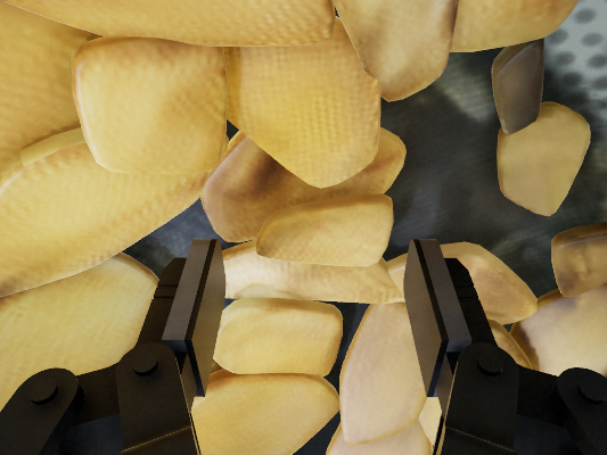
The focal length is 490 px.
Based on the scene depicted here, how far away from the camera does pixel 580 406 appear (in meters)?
0.092

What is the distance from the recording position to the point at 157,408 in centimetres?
9.2

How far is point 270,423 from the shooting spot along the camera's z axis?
0.611 feet

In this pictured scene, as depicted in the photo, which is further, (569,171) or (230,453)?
(230,453)

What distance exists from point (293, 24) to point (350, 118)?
1.15 inches

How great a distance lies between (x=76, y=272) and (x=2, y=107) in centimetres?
5.9

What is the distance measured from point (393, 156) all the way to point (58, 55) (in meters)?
0.082

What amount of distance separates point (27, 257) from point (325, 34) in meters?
0.098

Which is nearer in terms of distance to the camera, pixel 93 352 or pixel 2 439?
pixel 2 439

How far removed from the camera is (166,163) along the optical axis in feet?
0.377

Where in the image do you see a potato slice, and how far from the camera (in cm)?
[121,121], 10.5 cm

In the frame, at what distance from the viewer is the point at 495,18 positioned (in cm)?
9.7

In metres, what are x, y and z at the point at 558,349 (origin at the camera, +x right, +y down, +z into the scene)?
(0.083, 0.040, 0.156)

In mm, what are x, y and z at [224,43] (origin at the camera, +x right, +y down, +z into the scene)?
(-16, -38, 100)

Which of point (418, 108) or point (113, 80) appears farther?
point (418, 108)

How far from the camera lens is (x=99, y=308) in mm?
155

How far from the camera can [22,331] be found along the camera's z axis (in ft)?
0.479

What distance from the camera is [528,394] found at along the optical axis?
0.099m
